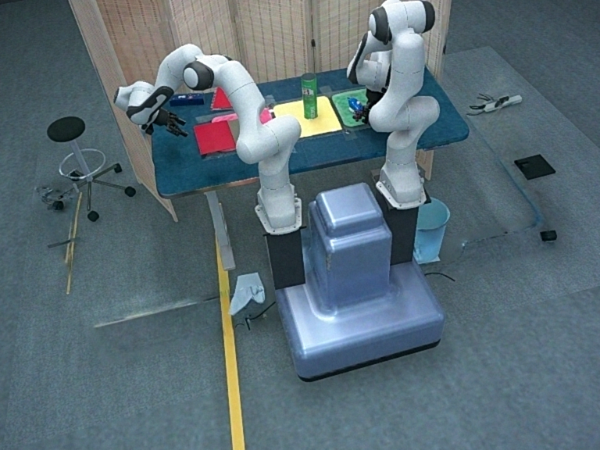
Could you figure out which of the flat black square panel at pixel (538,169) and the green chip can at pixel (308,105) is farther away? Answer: the flat black square panel
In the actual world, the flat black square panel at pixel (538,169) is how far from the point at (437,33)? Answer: about 3.7 feet
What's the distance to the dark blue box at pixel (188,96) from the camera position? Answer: about 8.9 feet
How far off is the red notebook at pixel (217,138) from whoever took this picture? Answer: about 8.1 feet
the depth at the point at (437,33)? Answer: about 8.8 feet
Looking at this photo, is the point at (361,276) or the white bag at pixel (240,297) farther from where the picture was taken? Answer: the white bag at pixel (240,297)
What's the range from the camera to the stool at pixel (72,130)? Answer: about 9.9 feet
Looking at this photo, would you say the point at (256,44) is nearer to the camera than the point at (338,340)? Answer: no
